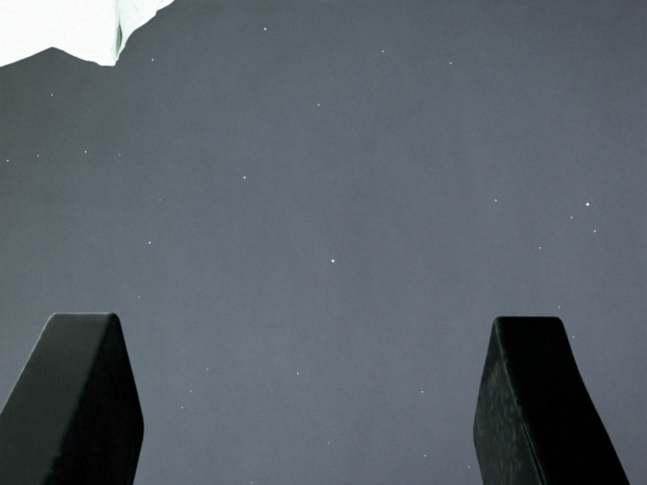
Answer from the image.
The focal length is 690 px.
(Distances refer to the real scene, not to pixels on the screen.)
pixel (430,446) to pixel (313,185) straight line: 15.9 cm.
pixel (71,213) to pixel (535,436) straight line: 34.6 cm.
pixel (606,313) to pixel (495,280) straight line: 5.2 cm.
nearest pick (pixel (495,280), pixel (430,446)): Pixel (495,280).
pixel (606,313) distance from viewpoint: 31.7 cm.
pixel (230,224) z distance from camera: 34.9 cm.
